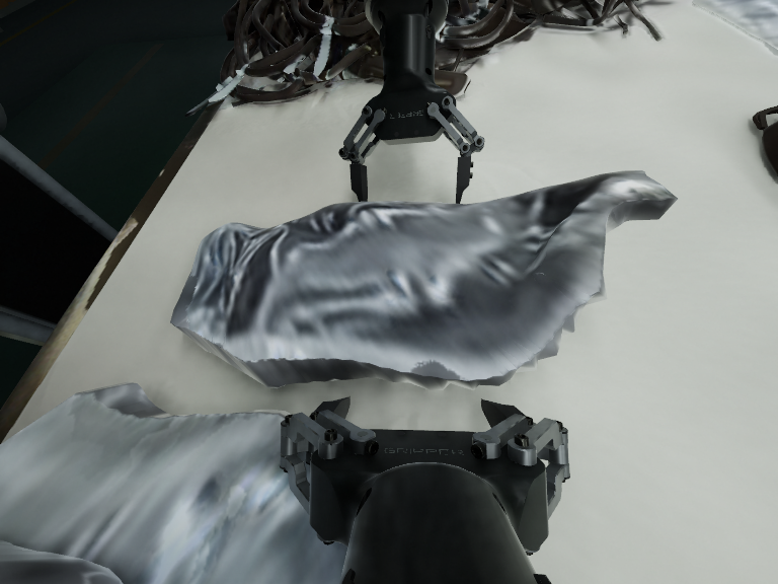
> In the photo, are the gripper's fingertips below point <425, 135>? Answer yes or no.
Yes.
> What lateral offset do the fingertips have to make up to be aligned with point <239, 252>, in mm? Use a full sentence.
Measured sideways from the fingers, the position of point <239, 252> is 172 millimetres to the left.
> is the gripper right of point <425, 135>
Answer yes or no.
no
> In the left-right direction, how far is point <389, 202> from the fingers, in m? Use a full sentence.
Compared with the fingertips, point <389, 202> sits off to the side by 0.021 metres to the left.
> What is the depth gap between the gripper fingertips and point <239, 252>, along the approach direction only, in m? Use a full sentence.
Along where the gripper points, the separation between its tips and point <239, 252> is 0.020 metres.
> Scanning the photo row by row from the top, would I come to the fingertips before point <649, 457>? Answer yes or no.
Yes.
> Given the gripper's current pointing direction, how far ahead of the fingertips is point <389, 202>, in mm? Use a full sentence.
Only counting the approach direction, point <389, 202> is forward of the fingertip plane by 9 millimetres.
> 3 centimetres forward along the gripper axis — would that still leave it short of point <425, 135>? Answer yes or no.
no
